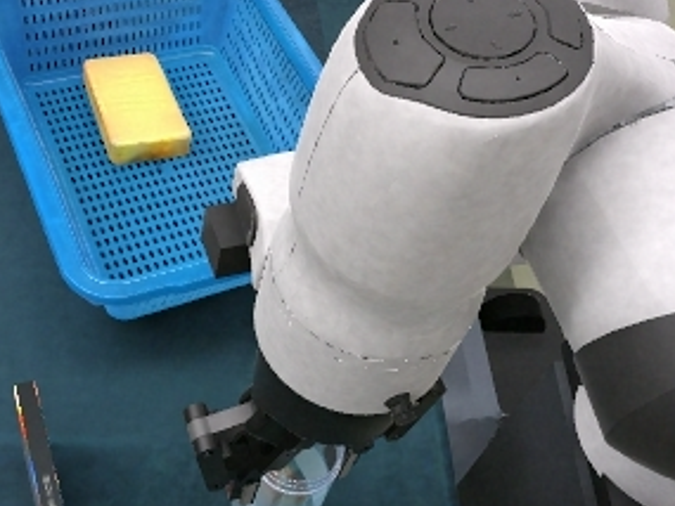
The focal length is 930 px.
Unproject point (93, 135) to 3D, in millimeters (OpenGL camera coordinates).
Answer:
(-219, 105, -835)

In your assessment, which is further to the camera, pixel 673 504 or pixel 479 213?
pixel 673 504

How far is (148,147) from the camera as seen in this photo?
2.670ft

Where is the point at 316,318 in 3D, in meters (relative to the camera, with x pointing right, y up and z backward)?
(-0.008, -0.024, -0.346)

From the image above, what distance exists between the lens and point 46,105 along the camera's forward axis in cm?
84.5

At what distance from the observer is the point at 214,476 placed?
47.1cm

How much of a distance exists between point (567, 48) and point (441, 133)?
0.153 feet

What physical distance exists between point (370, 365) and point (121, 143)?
20.00 inches

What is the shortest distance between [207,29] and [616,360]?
0.700 m

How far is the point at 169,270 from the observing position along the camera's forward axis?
0.652 metres

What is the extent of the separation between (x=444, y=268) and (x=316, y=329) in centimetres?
6.7

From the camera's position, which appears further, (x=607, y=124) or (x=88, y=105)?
(x=88, y=105)

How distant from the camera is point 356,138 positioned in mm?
279

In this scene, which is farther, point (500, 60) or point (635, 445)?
point (635, 445)

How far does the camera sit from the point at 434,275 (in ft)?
1.004

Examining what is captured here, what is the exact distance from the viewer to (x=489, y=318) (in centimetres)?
160.7

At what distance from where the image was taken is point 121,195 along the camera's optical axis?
803 mm

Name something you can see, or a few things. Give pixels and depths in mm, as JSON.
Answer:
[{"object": "yellow sponge", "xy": [129, 88], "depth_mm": 839}, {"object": "thin flat box", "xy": [46, 474], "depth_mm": 557}]
